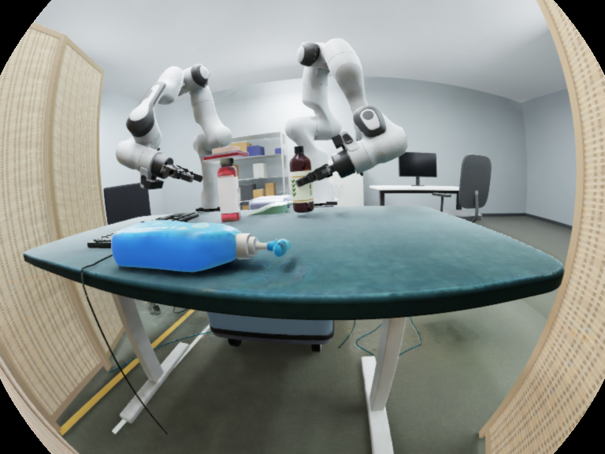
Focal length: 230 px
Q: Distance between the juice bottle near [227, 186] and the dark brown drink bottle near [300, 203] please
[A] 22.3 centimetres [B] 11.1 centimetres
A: A
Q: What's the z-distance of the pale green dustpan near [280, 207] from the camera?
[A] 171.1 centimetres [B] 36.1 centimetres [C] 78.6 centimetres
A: C
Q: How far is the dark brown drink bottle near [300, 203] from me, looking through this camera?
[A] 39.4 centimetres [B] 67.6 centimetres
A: B
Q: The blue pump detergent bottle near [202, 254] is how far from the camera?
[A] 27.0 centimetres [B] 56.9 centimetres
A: A
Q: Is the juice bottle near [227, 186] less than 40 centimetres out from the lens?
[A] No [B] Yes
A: A
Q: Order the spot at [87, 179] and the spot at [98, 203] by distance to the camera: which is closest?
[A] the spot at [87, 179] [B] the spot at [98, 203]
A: A
